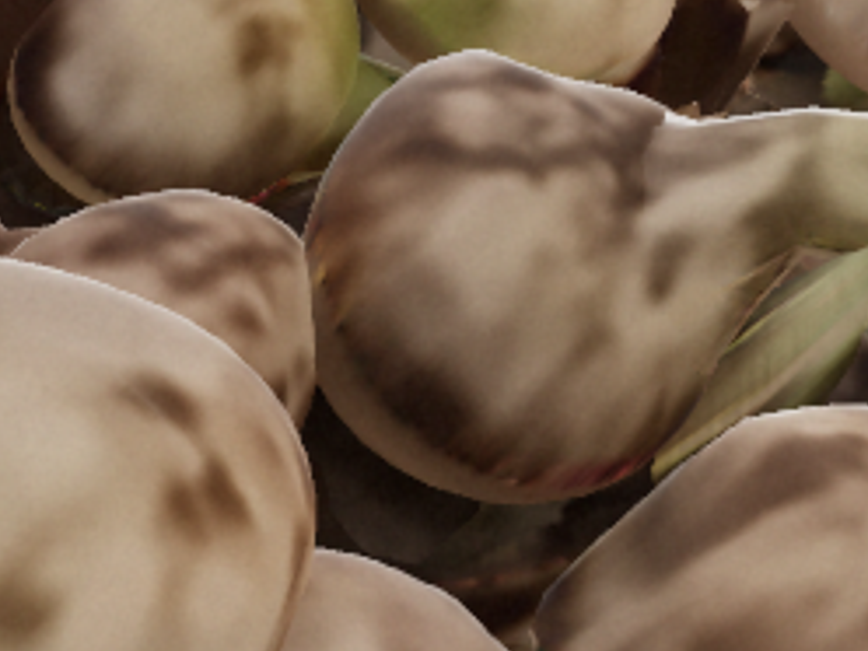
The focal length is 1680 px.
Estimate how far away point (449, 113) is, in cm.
17.1
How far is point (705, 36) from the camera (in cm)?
23.5
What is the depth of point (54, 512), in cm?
10.2
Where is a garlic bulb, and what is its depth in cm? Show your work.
Position in the image: (519, 222)
Edge pixels: (562, 500), (629, 91)
Size in pixels = √((629 − 562)² + (500 − 91)²) = 414 px
Physical size ≈ 4.4 cm
Distance from the camera = focal length × physical size / size in pixels = 1680 × 4.4 / 414 = 17.9 cm
